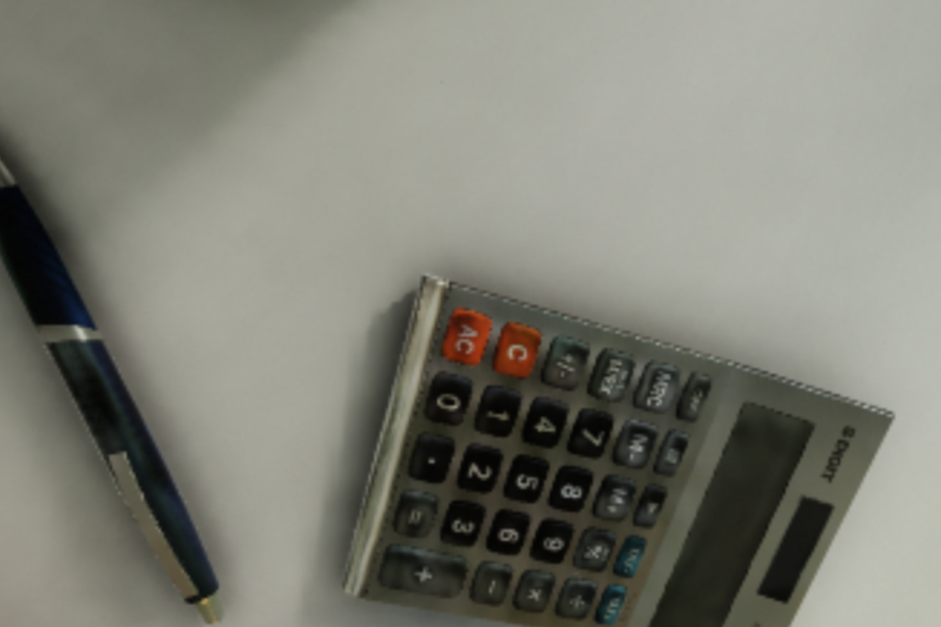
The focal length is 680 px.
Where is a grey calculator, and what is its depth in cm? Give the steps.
Pixel: (533, 527)
Endpoints: (379, 432), (822, 557)
Size in pixels = √((822 − 379)² + (557 − 432)²) = 460 px
True size ≈ 14.0 cm
Depth = focal length × true size / size in pixels = 680 × 14.0 / 460 = 20.7 cm
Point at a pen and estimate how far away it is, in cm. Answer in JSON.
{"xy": [27, 234], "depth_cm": 15.5}
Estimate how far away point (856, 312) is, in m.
0.22
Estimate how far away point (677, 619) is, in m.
0.22
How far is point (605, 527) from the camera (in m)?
0.21
